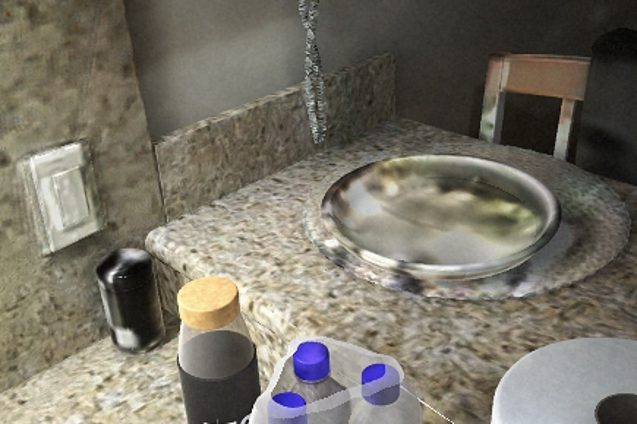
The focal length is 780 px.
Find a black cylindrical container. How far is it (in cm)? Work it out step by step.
Position in the image: (142, 318)
Edge pixels: (120, 248), (143, 353)
Apparent size = sqrt((143 - 120)^2 + (353 - 248)^2) = 107 px
Real size: about 13.2 cm
Depth = focal length * real size / apparent size = 780 * 13.2 / 107 = 96.2 cm
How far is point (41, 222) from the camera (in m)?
0.874
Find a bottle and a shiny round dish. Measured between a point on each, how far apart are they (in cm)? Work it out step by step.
Bottle: at (292, 399), depth: about 60.4 cm
Shiny round dish: at (504, 220), depth: about 91.3 cm
Gap across the image: about 29.9 cm
Depth gap = 91.3 - 60.4 = 30.9 cm
Total distance = sqrt(gap across the image^2 + depth gap^2) = sqrt(29.9^2 + 30.9^2) = 43.0 cm
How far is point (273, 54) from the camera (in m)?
1.045
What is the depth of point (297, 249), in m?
0.914
